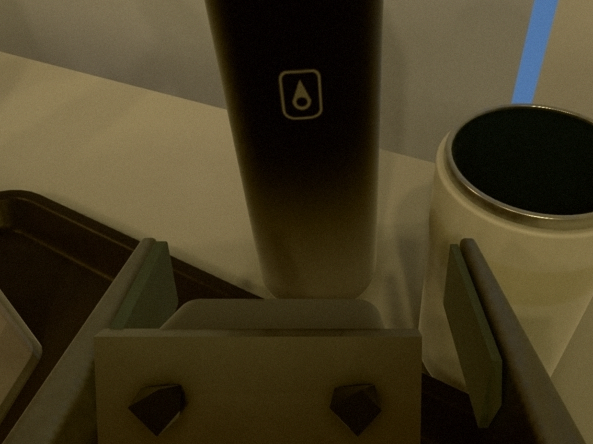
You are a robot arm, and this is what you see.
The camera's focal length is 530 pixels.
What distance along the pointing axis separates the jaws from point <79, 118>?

around 34 centimeters

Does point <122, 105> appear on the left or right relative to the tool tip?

left

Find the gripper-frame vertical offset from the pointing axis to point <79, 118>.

down by 8 centimeters

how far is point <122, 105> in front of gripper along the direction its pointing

around 35 centimeters

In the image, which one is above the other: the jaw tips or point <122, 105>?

point <122, 105>

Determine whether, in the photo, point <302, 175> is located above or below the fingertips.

above

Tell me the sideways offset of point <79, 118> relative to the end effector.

left by 22 centimeters

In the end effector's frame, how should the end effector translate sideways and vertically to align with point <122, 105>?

left by 19 centimeters, down by 7 centimeters

